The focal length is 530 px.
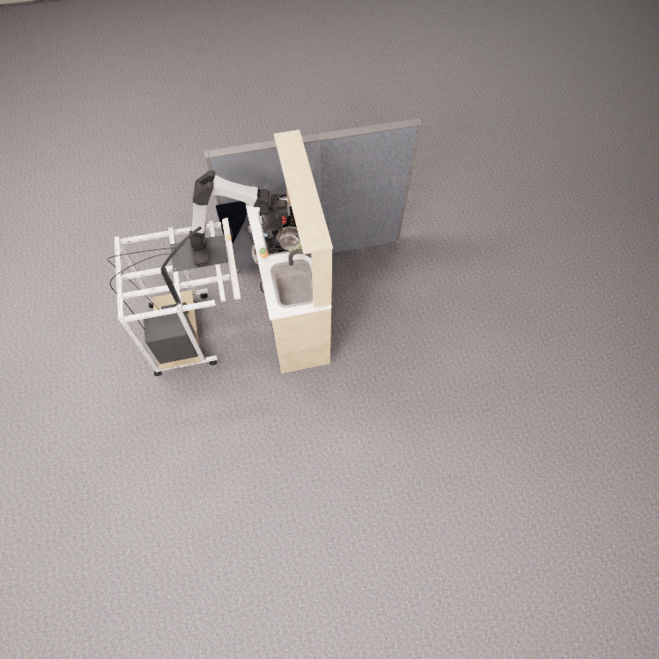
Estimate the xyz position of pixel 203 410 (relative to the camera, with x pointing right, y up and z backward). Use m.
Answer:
(-0.670, -0.427, -2.793)

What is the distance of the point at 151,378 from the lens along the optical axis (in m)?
2.876

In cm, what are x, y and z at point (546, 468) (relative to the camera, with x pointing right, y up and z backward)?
(109.9, -70.2, -266.0)

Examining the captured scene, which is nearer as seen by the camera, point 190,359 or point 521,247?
point 190,359

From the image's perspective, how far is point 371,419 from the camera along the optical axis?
2.774 meters

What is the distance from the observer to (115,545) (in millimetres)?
2475

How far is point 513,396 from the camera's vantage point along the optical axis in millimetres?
2840

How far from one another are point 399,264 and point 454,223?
495 mm

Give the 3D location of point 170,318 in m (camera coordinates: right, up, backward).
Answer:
(-0.799, 0.055, -2.653)

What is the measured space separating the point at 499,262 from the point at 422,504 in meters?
1.564

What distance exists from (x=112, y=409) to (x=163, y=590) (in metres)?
0.950

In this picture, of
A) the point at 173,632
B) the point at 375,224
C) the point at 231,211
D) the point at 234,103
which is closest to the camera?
the point at 173,632

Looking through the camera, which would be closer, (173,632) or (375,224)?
(173,632)

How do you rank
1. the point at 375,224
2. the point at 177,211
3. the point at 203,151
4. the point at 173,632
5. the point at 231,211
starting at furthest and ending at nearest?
the point at 203,151 > the point at 177,211 > the point at 375,224 > the point at 231,211 > the point at 173,632

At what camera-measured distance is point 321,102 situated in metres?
3.926

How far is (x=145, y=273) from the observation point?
2.452m

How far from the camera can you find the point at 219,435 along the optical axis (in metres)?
2.728

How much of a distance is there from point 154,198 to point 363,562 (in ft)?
8.402

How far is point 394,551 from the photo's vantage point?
247.2 centimetres

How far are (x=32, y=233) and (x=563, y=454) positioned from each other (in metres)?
3.377

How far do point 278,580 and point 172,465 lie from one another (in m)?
0.766

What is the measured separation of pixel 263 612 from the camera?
2348 millimetres
